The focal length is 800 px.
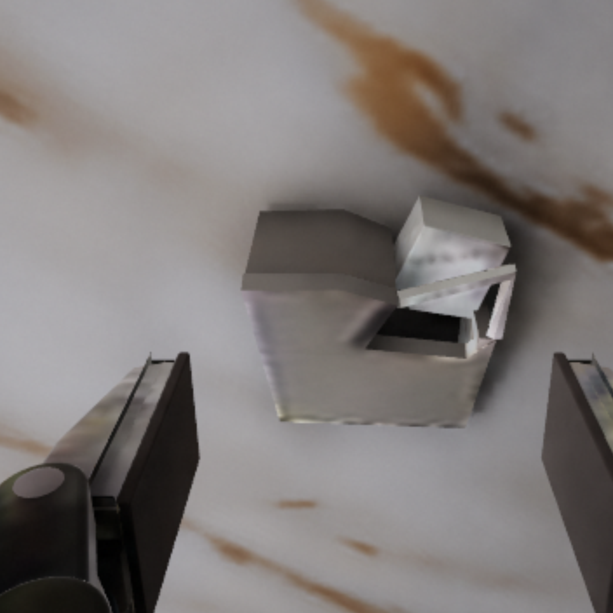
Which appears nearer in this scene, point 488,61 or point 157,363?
point 157,363

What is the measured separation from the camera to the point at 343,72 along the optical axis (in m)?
0.156

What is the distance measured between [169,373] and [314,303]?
39 millimetres

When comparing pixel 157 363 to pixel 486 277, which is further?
pixel 486 277

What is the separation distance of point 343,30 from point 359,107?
0.050ft

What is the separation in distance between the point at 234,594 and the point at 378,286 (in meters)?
0.135

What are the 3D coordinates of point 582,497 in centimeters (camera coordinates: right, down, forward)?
(3.6, 2.5, 10.3)

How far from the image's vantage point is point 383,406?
18.7cm

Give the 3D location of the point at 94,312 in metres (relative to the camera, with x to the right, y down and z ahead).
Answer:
(-0.049, 0.001, 0.190)

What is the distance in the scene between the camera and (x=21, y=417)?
0.684 ft

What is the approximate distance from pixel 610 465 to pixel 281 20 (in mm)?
102

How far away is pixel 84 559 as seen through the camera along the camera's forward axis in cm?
7.5

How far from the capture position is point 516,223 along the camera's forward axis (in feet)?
0.563

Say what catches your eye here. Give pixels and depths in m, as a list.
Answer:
- small grey bracket (331,363): 0.169 m

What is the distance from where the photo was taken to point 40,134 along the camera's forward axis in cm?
16.7

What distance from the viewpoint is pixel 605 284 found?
17.9cm

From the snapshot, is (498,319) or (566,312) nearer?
(498,319)

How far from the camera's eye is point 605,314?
183 millimetres
